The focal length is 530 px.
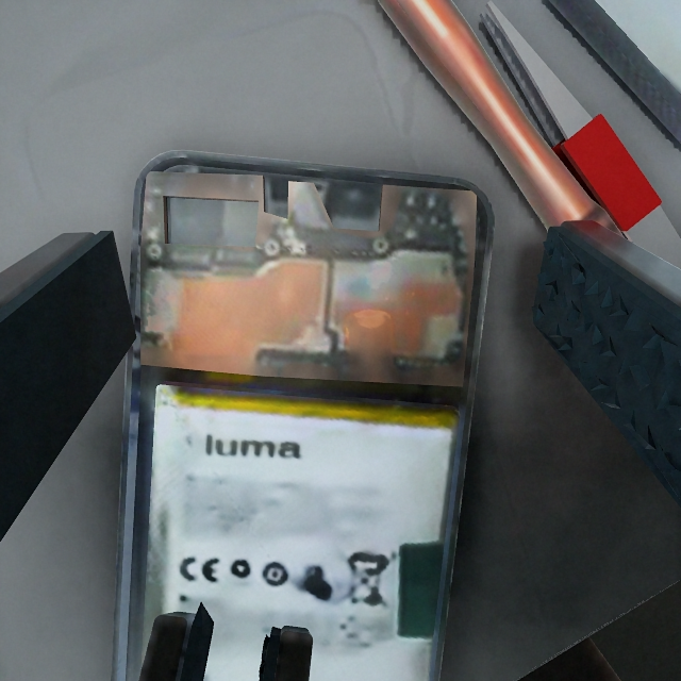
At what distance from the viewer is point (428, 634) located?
0.116 m

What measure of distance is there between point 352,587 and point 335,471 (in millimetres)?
26

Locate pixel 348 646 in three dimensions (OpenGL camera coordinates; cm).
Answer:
(0.2, -6.7, -11.6)

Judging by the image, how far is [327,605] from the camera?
0.115 metres

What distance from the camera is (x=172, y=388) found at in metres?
0.109

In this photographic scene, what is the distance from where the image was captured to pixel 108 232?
3.41 inches

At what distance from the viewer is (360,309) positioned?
109 millimetres

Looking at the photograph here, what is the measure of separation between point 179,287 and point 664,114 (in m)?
0.105

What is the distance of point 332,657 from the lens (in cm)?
11.6

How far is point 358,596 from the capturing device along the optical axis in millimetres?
115

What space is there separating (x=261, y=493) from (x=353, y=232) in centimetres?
5.8

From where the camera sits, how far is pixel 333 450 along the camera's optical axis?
11.1 cm

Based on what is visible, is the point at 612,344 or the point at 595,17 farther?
the point at 595,17

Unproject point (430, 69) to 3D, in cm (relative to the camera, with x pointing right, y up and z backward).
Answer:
(1.8, 5.3, -10.5)

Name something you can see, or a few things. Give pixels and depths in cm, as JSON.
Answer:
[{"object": "copper screwdriver", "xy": [472, 78], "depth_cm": 10.1}]

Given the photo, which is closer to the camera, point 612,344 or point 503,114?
point 612,344

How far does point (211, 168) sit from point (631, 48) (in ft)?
0.281
